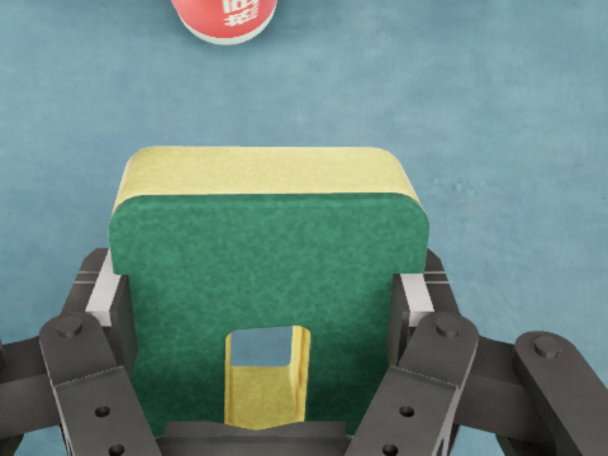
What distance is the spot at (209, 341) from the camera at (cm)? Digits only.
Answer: 17.0
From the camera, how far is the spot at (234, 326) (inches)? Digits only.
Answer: 6.6
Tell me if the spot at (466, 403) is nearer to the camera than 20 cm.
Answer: Yes.
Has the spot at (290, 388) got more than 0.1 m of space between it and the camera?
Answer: Yes.
